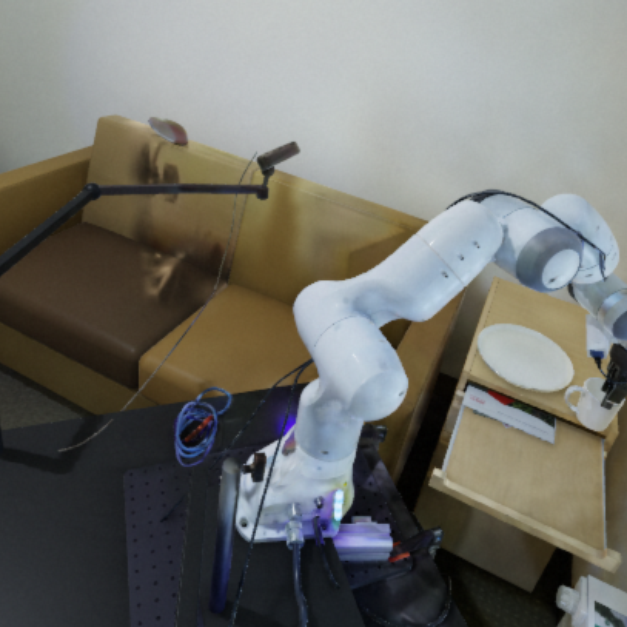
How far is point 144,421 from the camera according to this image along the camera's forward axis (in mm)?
1213

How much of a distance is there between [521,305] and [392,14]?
1088 mm

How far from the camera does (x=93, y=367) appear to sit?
6.321 feet

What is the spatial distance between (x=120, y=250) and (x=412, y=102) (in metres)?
1.272

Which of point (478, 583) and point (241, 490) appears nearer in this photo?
point (241, 490)

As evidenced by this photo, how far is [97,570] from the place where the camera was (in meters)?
0.980

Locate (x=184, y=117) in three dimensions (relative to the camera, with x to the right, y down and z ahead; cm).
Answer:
(-57.5, -88.1, 235.2)

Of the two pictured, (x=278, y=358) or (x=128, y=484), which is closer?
(x=128, y=484)

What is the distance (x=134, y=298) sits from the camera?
6.530 ft

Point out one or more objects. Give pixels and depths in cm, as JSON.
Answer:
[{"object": "brochure", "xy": [529, 422], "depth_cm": 141.4}, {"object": "white plate", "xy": [521, 356], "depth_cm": 155.2}]

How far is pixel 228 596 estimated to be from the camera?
2.985ft

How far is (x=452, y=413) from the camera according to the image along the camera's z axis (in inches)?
60.92

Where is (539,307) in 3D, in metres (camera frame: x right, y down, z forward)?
(0.740, -0.032, 1.771)

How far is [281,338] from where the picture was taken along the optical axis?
192.8 centimetres

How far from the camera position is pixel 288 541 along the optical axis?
3.100 feet

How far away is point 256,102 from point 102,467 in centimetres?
155.4

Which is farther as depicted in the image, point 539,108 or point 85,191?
point 539,108

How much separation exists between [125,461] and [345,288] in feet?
1.920
